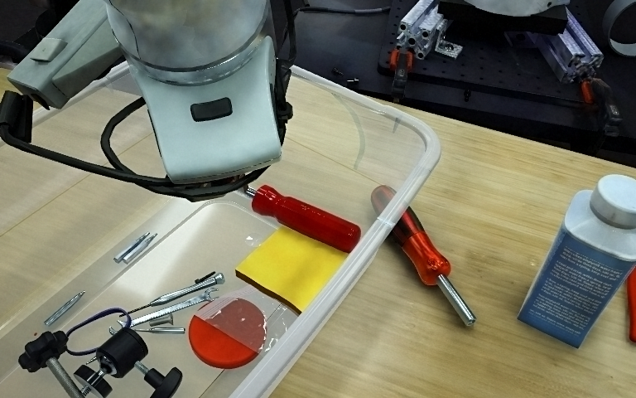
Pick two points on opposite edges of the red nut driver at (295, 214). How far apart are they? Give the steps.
True span ≈ 2.8 cm
Endpoints: (290, 228), (302, 201)
Apparent span = √((302 − 290)² + (228 − 201)²) = 30 px
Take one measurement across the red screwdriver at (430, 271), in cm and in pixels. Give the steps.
True span ≈ 2.9 cm
Endpoints: (420, 279), (447, 260)
Apparent span = √((447 − 420)² + (279 − 260)²) = 33 px
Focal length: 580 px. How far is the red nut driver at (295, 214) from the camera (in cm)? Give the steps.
Depth = focal length × true span ÷ apparent span = 580 × 2.8 ÷ 30 = 54.1 cm
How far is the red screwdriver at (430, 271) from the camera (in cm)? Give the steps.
Depth = focal length × true span ÷ apparent span = 580 × 2.9 ÷ 33 = 51.0 cm
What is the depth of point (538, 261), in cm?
55.3
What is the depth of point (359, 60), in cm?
81.1
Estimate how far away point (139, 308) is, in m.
0.483
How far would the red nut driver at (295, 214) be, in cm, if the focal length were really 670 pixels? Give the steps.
Depth = focal length × true span ÷ apparent span = 670 × 2.8 ÷ 30 = 62.5 cm
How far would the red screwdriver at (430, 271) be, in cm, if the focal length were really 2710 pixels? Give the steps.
Depth = focal length × true span ÷ apparent span = 2710 × 2.9 ÷ 33 = 238.2 cm
